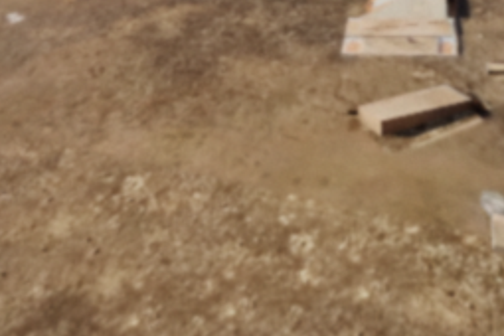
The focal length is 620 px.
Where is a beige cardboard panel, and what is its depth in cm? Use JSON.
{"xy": [356, 26], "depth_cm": 188.2}
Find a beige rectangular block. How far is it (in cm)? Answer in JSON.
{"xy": [398, 105], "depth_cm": 148.8}
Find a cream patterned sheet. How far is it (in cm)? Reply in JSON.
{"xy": [408, 46], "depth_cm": 176.3}
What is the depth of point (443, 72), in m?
1.646
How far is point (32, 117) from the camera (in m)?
1.705
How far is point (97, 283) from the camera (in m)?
1.208
